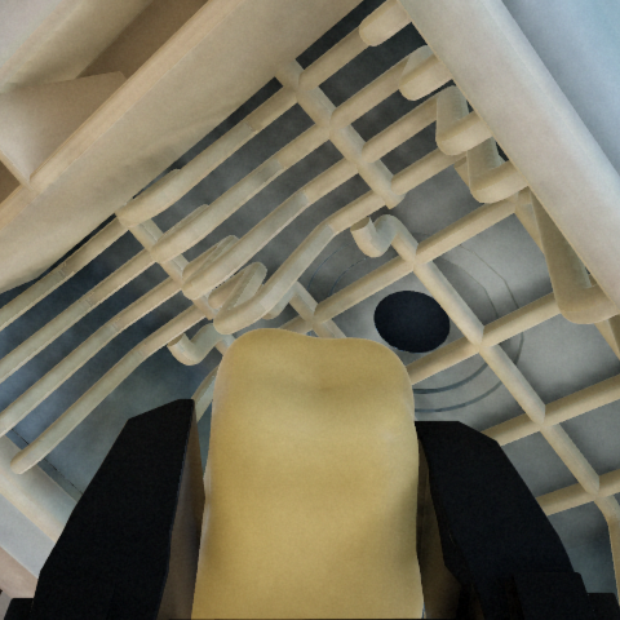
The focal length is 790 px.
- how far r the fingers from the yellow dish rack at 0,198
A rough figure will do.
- About 0.09 m
